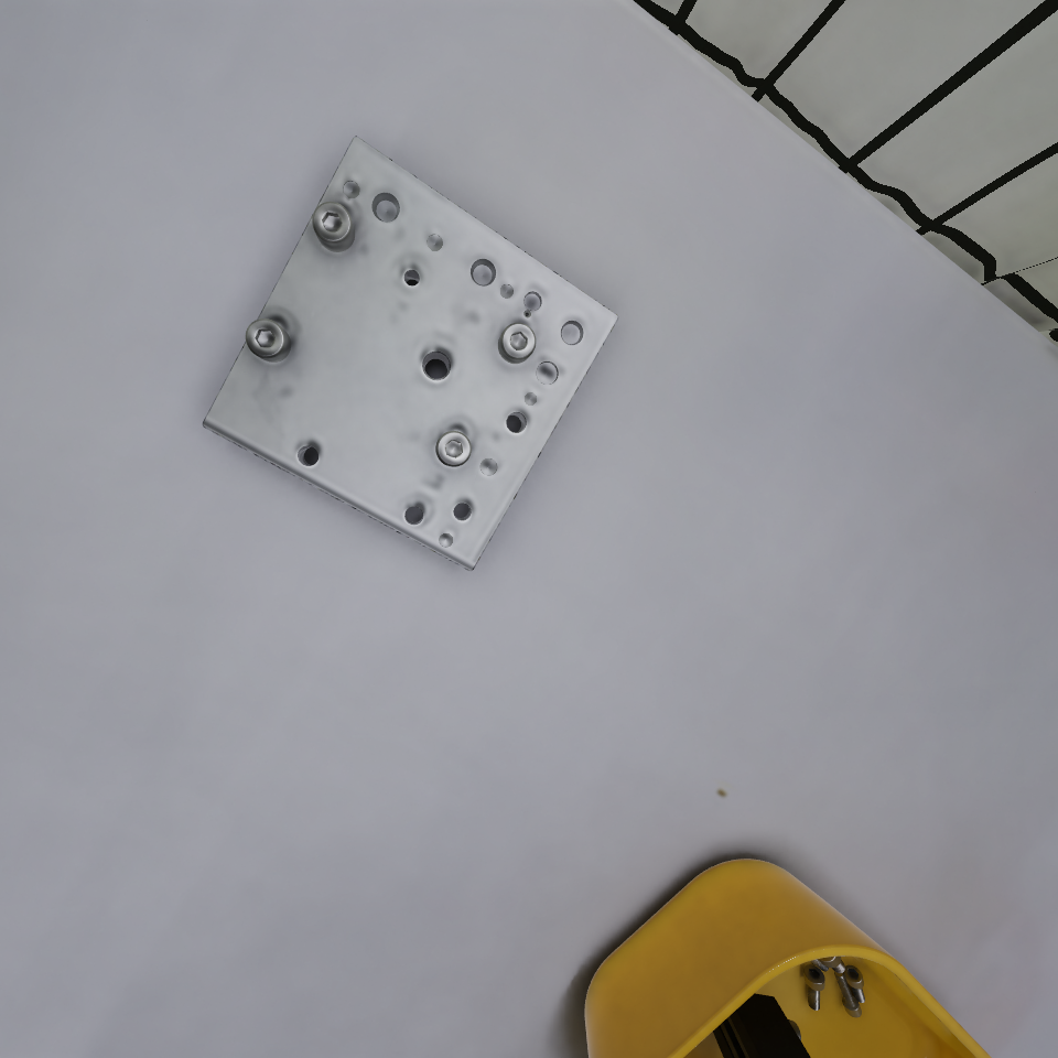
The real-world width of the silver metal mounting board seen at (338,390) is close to 11.5 cm.
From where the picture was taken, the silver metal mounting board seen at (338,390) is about 18.0 cm away.
